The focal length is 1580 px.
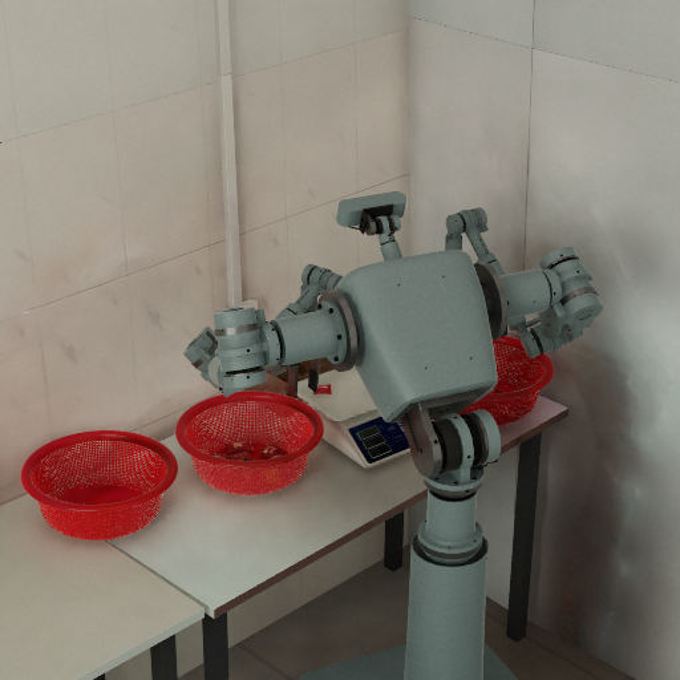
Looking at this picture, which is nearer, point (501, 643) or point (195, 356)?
point (195, 356)

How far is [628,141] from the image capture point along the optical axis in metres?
3.68

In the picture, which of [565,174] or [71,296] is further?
[565,174]

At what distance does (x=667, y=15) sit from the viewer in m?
3.50

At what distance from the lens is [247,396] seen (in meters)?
3.86

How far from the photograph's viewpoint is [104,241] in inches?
142.33

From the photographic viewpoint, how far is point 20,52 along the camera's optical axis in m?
3.31

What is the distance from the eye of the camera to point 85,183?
3.53 metres

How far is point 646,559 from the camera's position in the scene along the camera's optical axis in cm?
406.1

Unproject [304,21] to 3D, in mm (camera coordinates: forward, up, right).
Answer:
(3859, 778, -86)

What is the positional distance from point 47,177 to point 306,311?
2.232 ft

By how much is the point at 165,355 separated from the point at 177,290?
16.5 cm

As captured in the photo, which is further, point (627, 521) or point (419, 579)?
point (627, 521)

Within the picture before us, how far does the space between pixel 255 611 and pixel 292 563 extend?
3.246 ft

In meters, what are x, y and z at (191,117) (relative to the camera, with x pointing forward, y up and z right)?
(3.693, 0.521, -0.347)

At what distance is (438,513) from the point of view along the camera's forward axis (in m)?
3.21

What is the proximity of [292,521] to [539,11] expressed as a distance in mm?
1341
